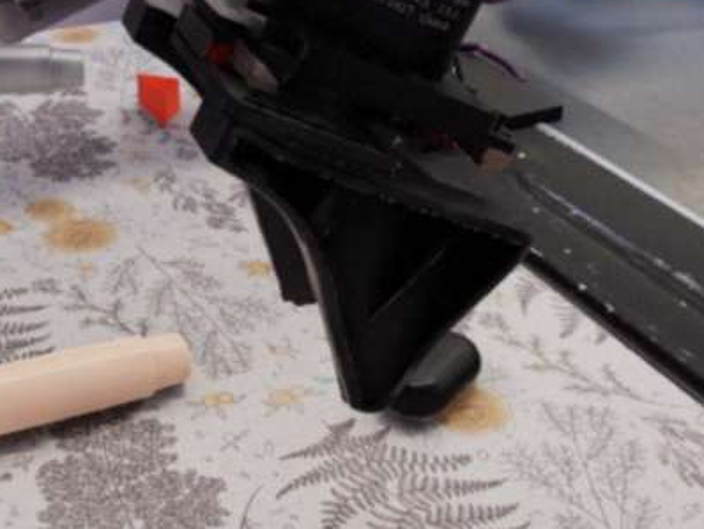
camera-to-spot at pixel 48,101 minus camera-to-spot at pixel 237,202?
a. 26 cm
b. 13 cm
Answer: b. 13 cm
camera-to-spot at pixel 126,207 minus camera-to-spot at pixel 644,416?
a. 12 cm
b. 18 cm
Answer: b. 18 cm
the depth at the spot at pixel 244,453?
a. 33 cm
b. 106 cm
c. 60 cm
d. 190 cm
Answer: c. 60 cm
What's the z-distance of the spot at pixel 225,490 from the camera?
a. 12 cm
b. 6 cm
c. 26 cm
d. 57 cm
Answer: d. 57 cm
Compute the depth of the spot at pixel 135,517 in camera coordinates.
a. 35 cm
b. 13 cm
c. 22 cm
d. 55 cm
Answer: d. 55 cm
